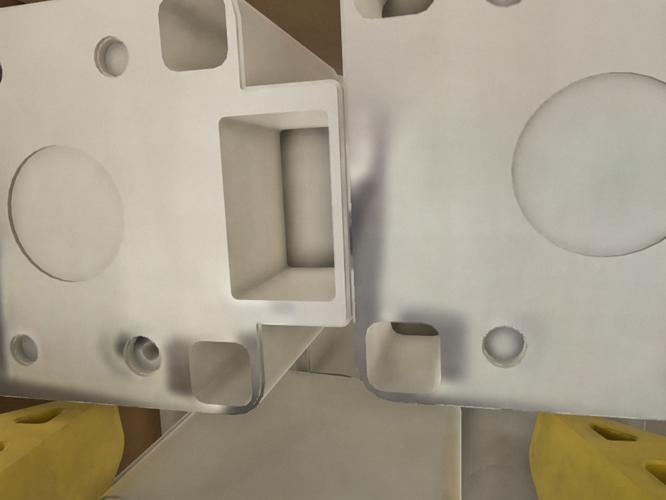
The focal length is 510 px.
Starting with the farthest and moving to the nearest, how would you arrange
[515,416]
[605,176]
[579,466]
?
1. [515,416]
2. [579,466]
3. [605,176]

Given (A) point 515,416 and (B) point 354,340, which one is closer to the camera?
(B) point 354,340

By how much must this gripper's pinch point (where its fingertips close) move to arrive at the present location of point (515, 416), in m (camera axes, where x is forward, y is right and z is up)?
(0.027, 0.046, -0.007)

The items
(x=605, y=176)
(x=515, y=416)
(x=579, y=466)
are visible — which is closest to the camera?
(x=605, y=176)

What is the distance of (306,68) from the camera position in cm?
9.4

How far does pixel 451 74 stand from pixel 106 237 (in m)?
0.05

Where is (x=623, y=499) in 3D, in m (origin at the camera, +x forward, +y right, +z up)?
(0.067, 0.039, -0.033)

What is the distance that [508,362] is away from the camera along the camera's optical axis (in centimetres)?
6.5

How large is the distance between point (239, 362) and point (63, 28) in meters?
0.06

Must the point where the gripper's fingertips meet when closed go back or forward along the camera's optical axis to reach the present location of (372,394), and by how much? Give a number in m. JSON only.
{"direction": "forward", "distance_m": 0.026}

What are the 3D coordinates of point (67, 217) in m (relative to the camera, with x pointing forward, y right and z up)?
(0.077, -0.041, 0.005)

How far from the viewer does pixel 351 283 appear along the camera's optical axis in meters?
0.07

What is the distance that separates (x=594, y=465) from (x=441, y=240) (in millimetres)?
43

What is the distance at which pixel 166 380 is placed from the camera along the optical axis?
7.7cm

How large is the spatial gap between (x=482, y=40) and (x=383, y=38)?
1.2cm

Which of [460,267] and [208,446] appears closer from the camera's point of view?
[460,267]

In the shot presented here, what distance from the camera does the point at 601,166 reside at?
0.06 metres

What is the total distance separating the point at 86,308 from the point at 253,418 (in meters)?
0.05

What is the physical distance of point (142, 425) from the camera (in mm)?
146

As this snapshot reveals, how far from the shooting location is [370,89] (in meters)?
0.06

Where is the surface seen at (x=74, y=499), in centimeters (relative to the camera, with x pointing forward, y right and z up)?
(8.2, -4.2, -4.0)

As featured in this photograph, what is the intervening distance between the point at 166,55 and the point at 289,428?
0.07 m

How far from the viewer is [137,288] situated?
7.5 centimetres

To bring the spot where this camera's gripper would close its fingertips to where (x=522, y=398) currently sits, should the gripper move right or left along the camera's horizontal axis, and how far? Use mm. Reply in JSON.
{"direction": "right", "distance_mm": 25}

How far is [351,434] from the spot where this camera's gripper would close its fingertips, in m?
0.01

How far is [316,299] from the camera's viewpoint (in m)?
0.07

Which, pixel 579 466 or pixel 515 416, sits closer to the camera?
pixel 579 466
